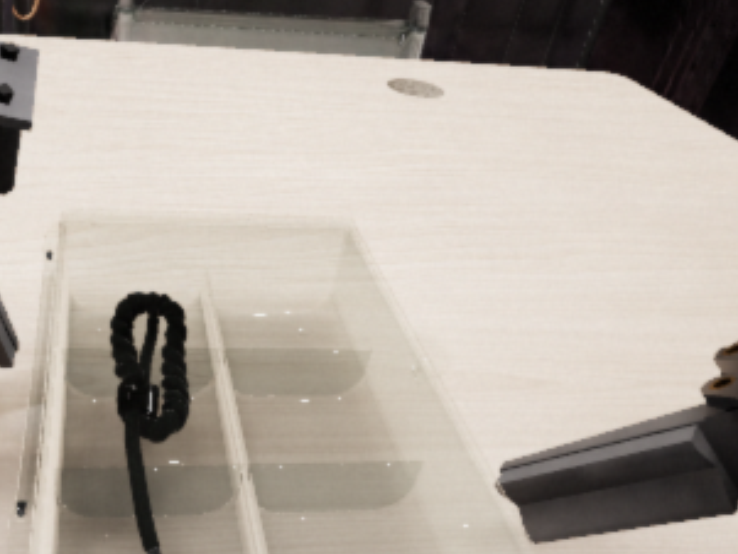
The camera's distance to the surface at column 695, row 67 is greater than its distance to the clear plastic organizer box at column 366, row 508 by 144 cm.
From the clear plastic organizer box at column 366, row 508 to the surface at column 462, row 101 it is 53 cm.
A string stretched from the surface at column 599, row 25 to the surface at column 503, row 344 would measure 174 cm.
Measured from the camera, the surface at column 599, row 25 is 193 cm away.
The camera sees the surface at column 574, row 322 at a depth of 39 cm.
